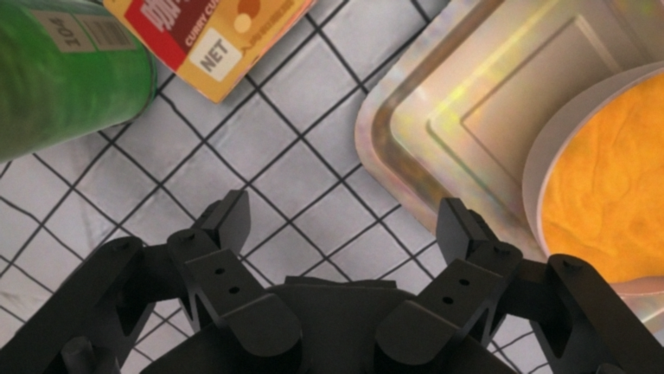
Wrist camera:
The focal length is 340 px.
Looking at the image, does the spot at [607, 152] sit to the right of the end effector? Return JSON. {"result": true}
The spot at [228, 85] is the target. How far do I shift sideways and vertically to align in millimetres? Return JSON. Count right and down as positive. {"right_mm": -61, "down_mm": -50}
Whether the spot at [511, 118] is to the gripper's right. Return JSON. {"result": true}
how far away is the spot at [607, 152] from the camera in this shot
Report lengths in millimetres. Return JSON. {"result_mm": 156}
In gripper-forward terms, how far away is the spot at [228, 85] from the tips in millimetres? Return JSON. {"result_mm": 38}
what depth is the spot at [511, 118] at
Report lengths in millimetres. Return JSON. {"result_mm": 195}
